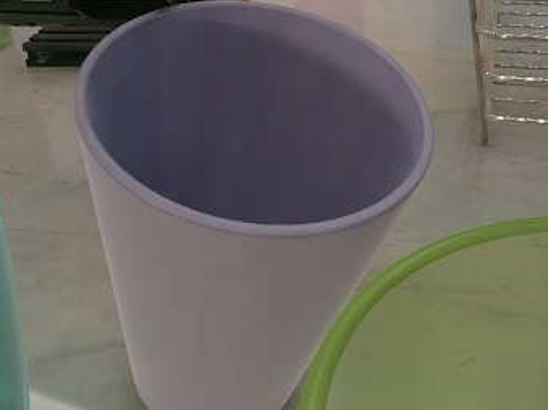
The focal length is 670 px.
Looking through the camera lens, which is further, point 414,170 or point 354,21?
point 354,21

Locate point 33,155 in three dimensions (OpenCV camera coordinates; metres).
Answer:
(-0.150, -0.031, 0.421)

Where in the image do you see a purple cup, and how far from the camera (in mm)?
(219, 273), 147 mm

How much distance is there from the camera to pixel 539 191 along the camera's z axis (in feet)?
1.196

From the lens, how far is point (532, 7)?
2.094ft

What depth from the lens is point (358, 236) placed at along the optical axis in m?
0.145

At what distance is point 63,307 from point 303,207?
0.431 ft

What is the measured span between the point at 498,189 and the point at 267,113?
19.8 centimetres

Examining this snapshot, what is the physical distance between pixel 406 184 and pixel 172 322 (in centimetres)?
6.8

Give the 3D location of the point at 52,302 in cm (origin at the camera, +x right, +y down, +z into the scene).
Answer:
(-9.8, 4.3, 30.4)

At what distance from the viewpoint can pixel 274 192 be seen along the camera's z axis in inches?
9.25

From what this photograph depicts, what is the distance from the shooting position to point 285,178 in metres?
0.229

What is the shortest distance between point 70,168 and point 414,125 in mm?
282

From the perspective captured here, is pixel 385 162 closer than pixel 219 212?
Yes

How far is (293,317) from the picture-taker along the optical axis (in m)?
0.167

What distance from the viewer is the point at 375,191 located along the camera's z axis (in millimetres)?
193

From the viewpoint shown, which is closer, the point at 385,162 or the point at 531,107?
the point at 385,162

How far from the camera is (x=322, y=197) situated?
0.729ft
